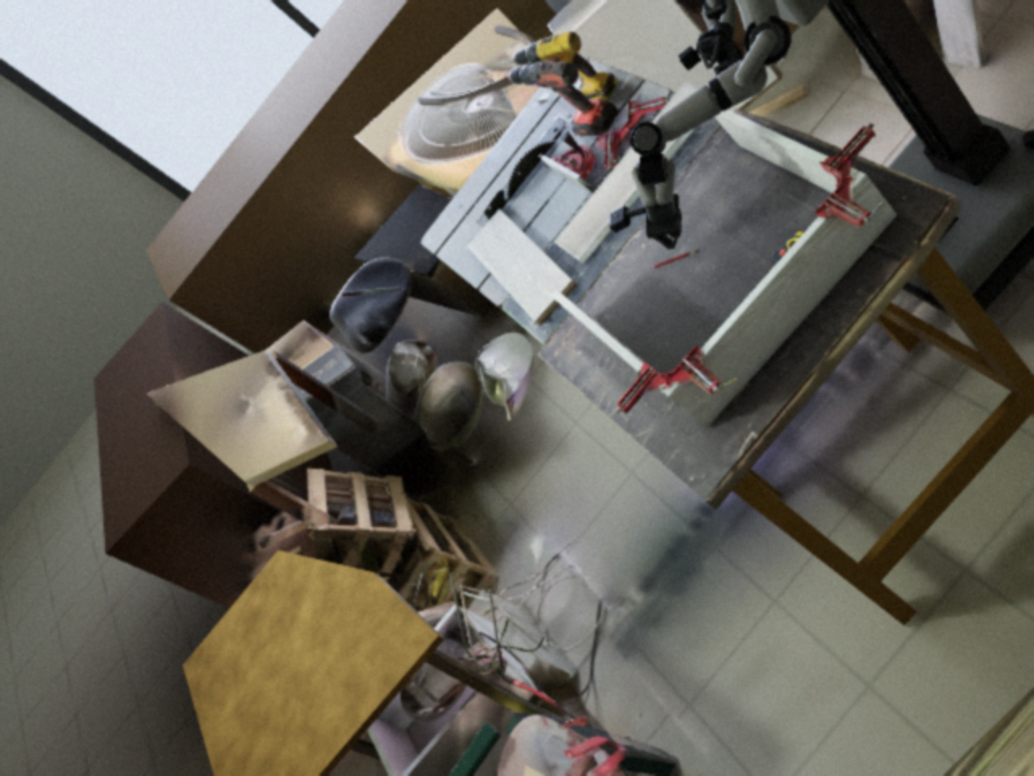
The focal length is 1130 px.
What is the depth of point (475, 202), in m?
3.100
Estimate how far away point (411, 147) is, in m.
4.051
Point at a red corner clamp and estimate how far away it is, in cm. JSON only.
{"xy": [687, 372], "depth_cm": 205.6}
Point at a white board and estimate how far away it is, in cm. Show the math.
Pixel: (535, 278)
Edge pixels: (502, 285), (539, 247)
Size in pixels = sqrt((539 - 502)^2 + (285 - 247)^2) = 53 px
Real size: about 13.0 cm
Depth = focal length * real size / size in pixels = 1130 * 13.0 / 53 = 277.2 cm
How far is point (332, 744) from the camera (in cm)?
258.0
